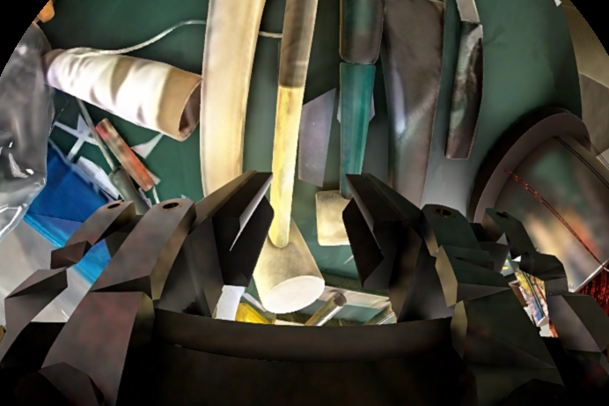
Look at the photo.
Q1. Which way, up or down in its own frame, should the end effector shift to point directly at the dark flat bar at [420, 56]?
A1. It's up in the gripper's frame.

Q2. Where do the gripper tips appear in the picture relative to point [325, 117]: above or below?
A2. In the picture, the gripper tips are below point [325, 117].

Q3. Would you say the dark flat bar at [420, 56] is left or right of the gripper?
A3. That's right.

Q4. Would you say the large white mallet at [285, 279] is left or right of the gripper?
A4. That's left.

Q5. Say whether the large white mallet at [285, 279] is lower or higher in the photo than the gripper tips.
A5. The large white mallet at [285, 279] is lower in the photo.

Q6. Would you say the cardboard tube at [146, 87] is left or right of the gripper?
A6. That's left.

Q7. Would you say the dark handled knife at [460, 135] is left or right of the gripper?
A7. That's right.

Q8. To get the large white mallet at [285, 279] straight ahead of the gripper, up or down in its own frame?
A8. Move the gripper down.

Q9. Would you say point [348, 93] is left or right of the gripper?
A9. That's right.

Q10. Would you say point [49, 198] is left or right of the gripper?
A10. That's left.

